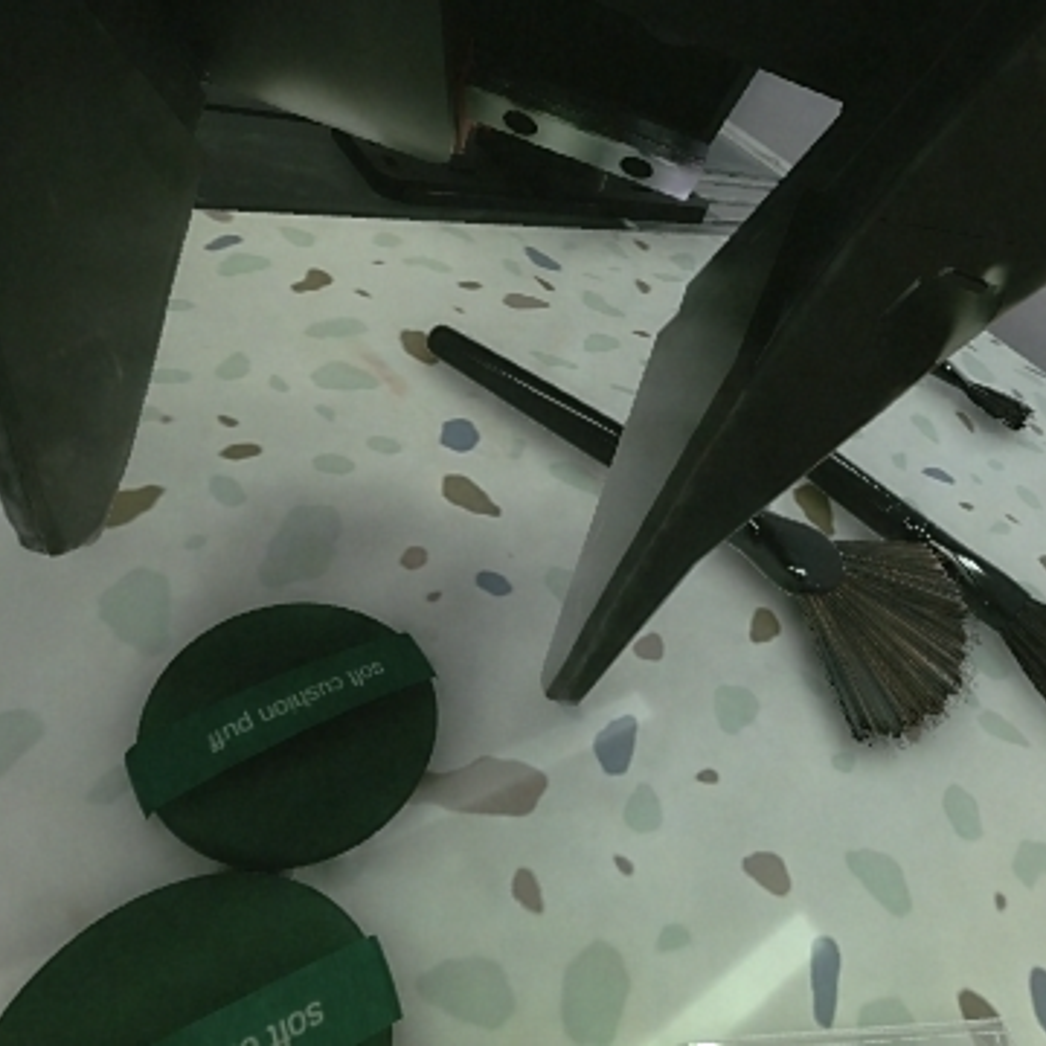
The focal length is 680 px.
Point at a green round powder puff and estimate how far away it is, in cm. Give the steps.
Location: (315, 780)
Endpoints: (156, 679), (415, 792)
Size in the image = √((415 − 156)² + (792 − 679)²) = 283 px
True size ≈ 5.2 cm
Depth = focal length × true size / size in the image = 680 × 5.2 / 283 = 12.5 cm
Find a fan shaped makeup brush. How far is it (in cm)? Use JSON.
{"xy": [864, 629], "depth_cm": 18.8}
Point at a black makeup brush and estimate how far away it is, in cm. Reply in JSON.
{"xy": [1044, 640], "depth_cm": 20.6}
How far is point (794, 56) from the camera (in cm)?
7.2
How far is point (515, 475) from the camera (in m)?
0.203
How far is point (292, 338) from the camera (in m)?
0.215
